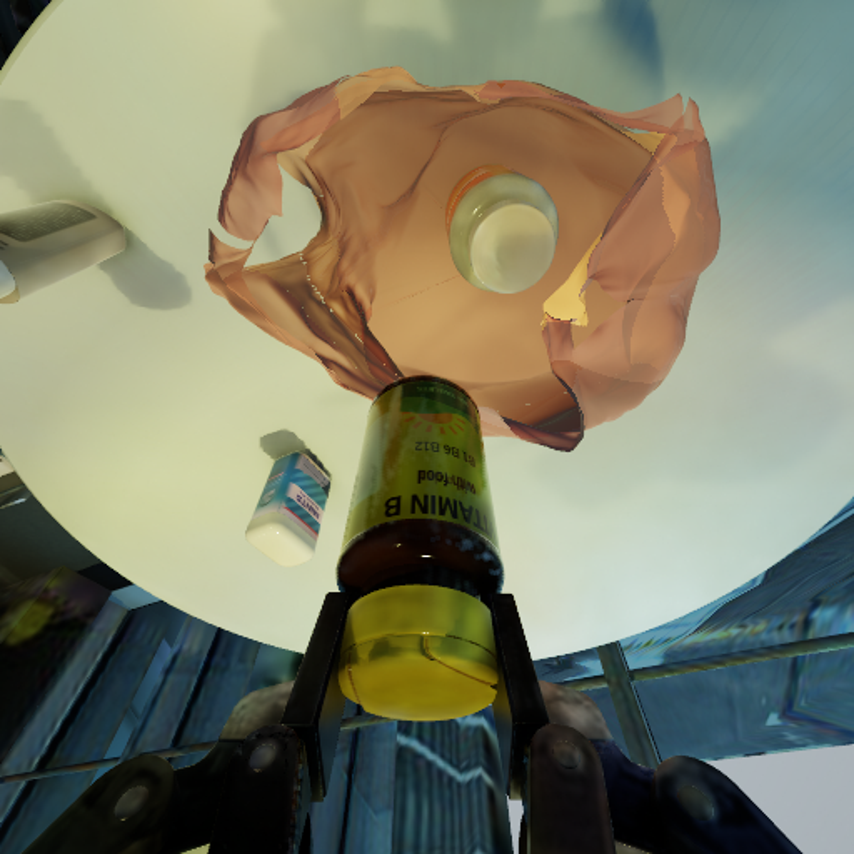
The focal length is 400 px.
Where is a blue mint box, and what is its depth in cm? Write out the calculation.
Pixel: (286, 502)
Opposite edges: (272, 560), (312, 462)
Apparent size = sqrt((312 - 272)**2 + (560 - 462)**2) = 106 px
Real size ~ 9.5 cm
Depth = focal length * real size / apparent size = 400 * 9.5 / 106 = 35.8 cm
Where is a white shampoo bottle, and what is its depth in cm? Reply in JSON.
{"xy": [74, 232], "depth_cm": 23.3}
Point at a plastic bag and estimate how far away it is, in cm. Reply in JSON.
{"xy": [396, 199], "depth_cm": 24.1}
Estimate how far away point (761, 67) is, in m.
0.22
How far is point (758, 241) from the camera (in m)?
0.28
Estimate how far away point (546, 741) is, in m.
0.07
